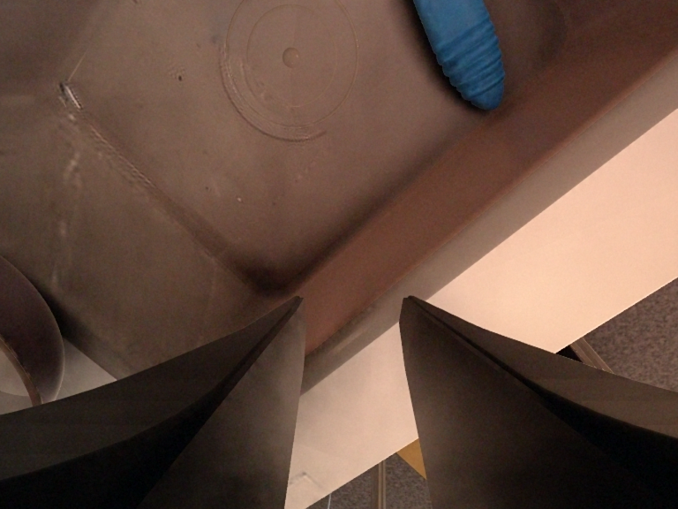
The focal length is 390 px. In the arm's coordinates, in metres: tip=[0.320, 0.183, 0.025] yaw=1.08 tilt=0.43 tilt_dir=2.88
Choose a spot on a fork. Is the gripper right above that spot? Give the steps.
Fork: pixel (478, 81)
Going straight down, the gripper lands at: (366, 217)
Gap right in the image ~ 0.042 m
Gap up in the image ~ 0.060 m
Image right, in the arm's axes = (cos(yaw), sin(yaw)) = (cos(1.08), sin(1.08)) = (0.471, 0.882)
Image up, in the arm's axes = (-sin(yaw), cos(yaw)) = (-0.882, 0.471)
Move = gap right * image right + gap up * image up = 0.042 * (0.471, 0.882) + 0.060 * (-0.882, 0.471) = (-0.033, 0.065) m
Goal = tip + move = (0.320, 0.183) + (-0.033, 0.065) = (0.287, 0.248) m
Length of the move = sqrt((-0.033)**2 + 0.065**2) = 0.073 m
Lined up (within 0.02 m)? 0.073 >= 0.02, so no
